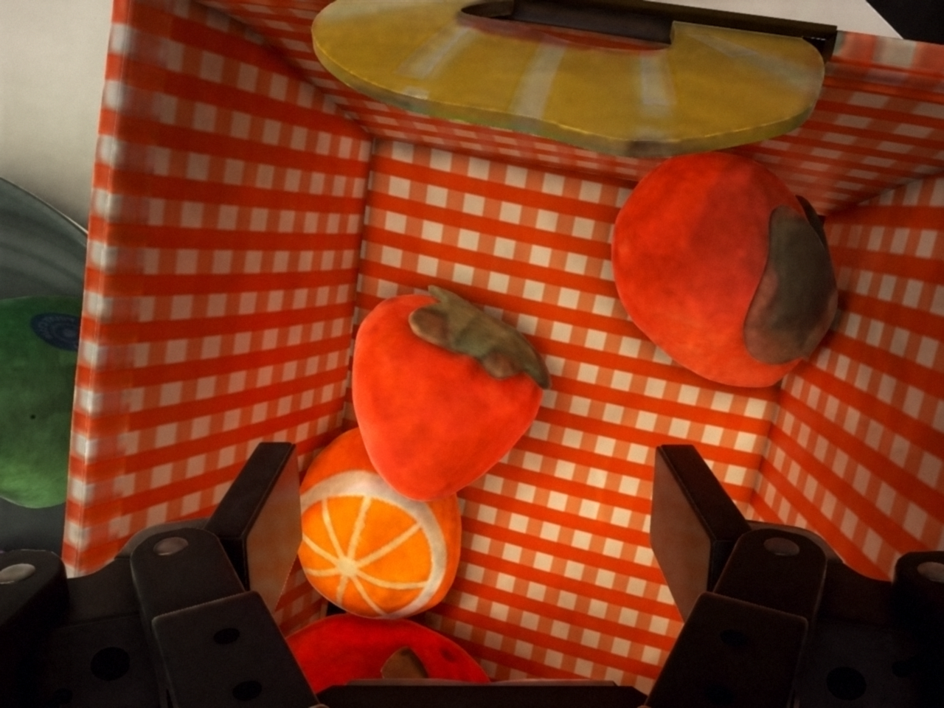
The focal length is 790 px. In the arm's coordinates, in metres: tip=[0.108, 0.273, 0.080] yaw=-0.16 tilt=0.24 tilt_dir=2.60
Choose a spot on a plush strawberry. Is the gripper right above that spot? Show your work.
Plush strawberry: at (412, 384)
Where the gripper would land: (513, 418)
Gap right in the picture ≈ -0.022 m
Gap up in the picture ≈ 0.012 m
Picture right, in the arm's axes = (cos(yaw), sin(yaw)) = (cos(-0.16), sin(-0.16)) = (0.987, -0.159)
Picture up, in the arm's axes = (-sin(yaw), cos(yaw)) = (0.159, 0.987)
Move = gap right × picture right + gap up × picture up = -0.022 × (0.987, -0.159) + 0.012 × (0.159, 0.987) = (-0.020, 0.015) m
Goal = tip + move = (0.108, 0.273) + (-0.020, 0.015) = (0.088, 0.288) m
Distance to move = √((-0.020)² + 0.015²) = 0.025 m
Lined up (within 0.02 m)? 0.025 ≥ 0.02, so no
